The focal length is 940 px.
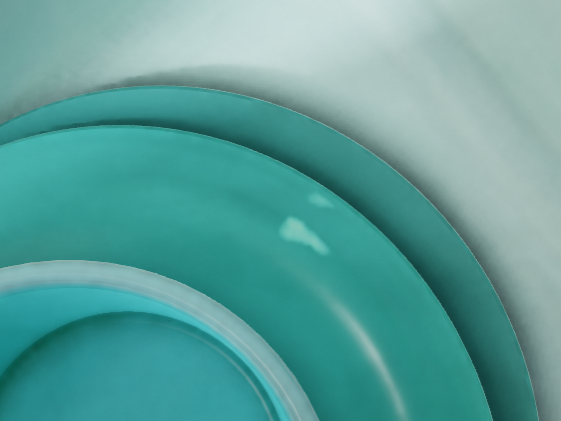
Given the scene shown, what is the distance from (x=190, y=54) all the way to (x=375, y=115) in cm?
2.7

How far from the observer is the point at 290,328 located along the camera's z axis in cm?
12.6

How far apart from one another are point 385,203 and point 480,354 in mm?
22

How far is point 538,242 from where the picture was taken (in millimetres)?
127

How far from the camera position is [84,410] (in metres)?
0.125

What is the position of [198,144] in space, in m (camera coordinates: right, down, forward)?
(-0.011, -0.008, 0.121)

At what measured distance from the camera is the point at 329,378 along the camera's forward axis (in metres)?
0.125

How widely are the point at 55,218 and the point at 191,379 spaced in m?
0.029

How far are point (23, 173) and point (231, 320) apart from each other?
1.99 inches

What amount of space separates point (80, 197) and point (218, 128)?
0.069 ft

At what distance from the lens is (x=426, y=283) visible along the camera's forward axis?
122 millimetres

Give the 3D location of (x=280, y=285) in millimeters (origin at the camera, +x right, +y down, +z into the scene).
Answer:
(0, 10, 126)

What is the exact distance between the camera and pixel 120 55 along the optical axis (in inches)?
5.15

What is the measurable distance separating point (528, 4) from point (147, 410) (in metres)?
0.070

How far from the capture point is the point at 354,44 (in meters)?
0.131

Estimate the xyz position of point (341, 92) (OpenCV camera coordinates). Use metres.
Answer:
(0.008, -0.016, 0.131)

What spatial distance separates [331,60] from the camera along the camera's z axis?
5.16 inches

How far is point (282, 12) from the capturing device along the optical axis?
13.2 centimetres
